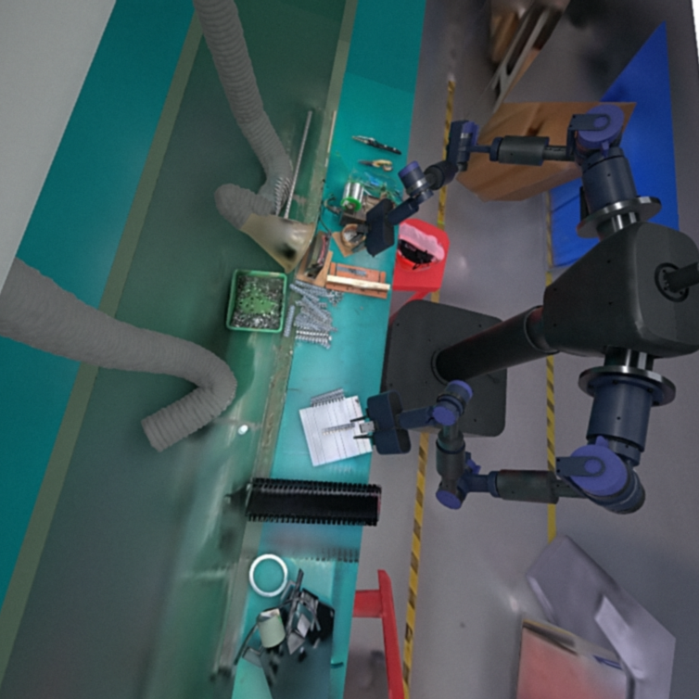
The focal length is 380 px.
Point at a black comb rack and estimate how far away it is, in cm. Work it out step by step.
Position in the image: (326, 504)
Edge pixels: (245, 499), (379, 504)
Size in the image = sqrt((379 - 245)**2 + (504 - 499)**2) = 134 px
Physical size ~ 39.6 cm
Distance = focal length * physical size / size in the image = 380 * 39.6 / 134 = 112.3 cm
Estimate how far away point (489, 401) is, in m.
1.718
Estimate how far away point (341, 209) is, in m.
1.374
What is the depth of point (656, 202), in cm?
89.2
